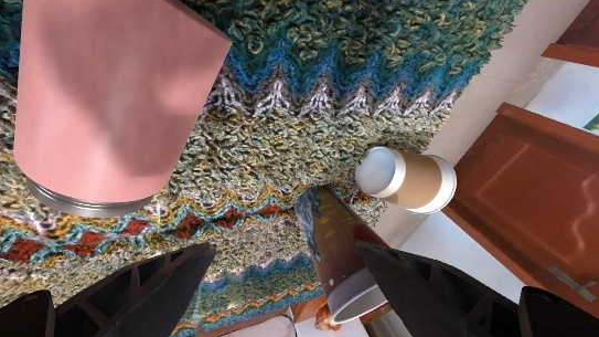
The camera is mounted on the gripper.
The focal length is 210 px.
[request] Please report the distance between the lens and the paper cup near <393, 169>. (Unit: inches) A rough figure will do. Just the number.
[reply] 9
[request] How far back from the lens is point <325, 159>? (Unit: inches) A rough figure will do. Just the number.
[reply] 9
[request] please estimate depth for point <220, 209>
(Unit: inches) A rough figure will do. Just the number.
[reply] 9
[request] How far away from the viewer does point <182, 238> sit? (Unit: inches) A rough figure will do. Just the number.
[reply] 8
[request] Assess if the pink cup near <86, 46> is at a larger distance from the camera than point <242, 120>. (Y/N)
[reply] N
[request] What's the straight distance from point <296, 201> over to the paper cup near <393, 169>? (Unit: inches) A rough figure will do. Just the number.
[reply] 4
